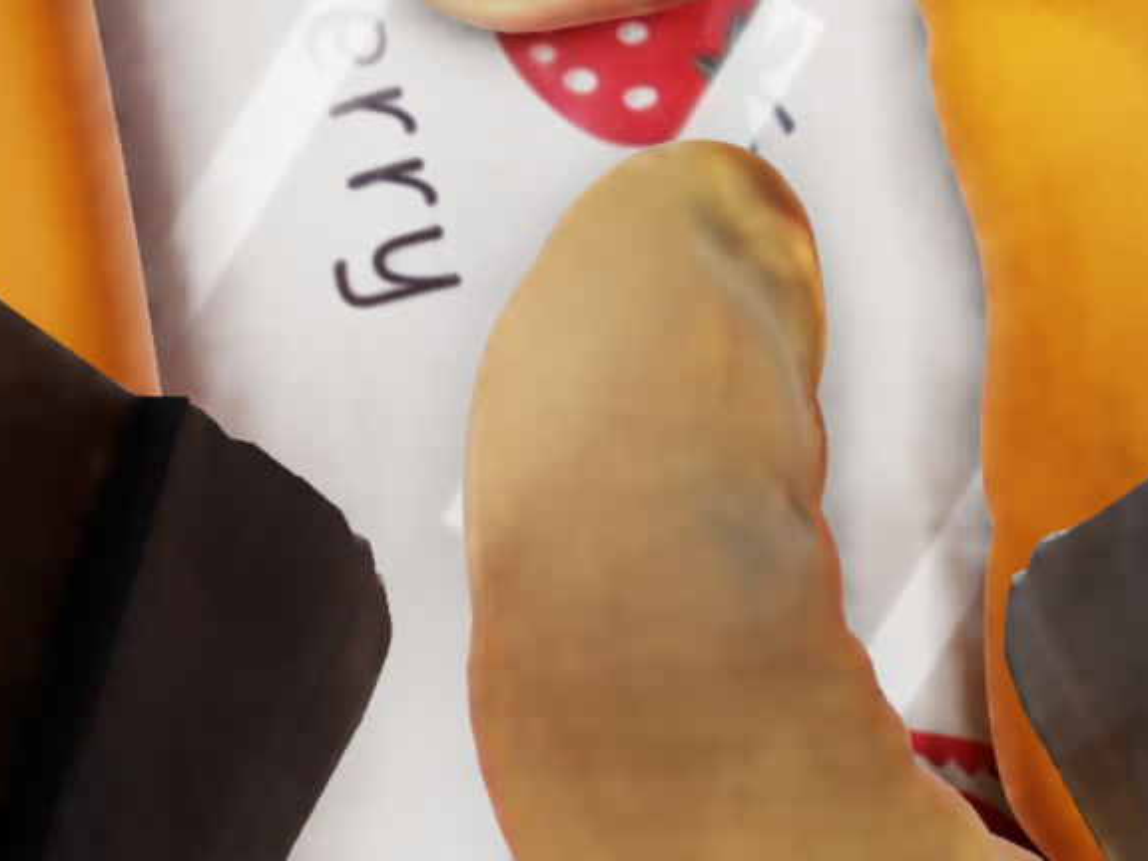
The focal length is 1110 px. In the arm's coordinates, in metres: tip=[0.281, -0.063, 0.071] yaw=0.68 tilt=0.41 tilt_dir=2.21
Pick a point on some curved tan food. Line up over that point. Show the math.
Curved tan food: at (706, 624)
Spot straight below the gripper: (695, 501)
Gap right in the picture ≈ 0.001 m
Gap up in the picture ≈ -0.013 m
Picture right, in the arm's axes = (cos(yaw), sin(yaw)) = (cos(0.68), sin(0.68)) = (0.778, 0.629)
Picture up, in the arm's axes = (-sin(yaw), cos(yaw)) = (-0.629, 0.778)
Move = gap right * picture right + gap up * picture up = 0.001 * (0.778, 0.629) + (-0.013) * (-0.629, 0.778) = (0.009, -0.009) m
New position = tip + move = (0.281, -0.063) + (0.009, -0.009) = (0.290, -0.072) m
Distance to move = sqrt(0.009^2 + (-0.009)^2) = 0.013 m
Lined up before moving (within 0.02 m)? 0.013 < 0.02, so yes
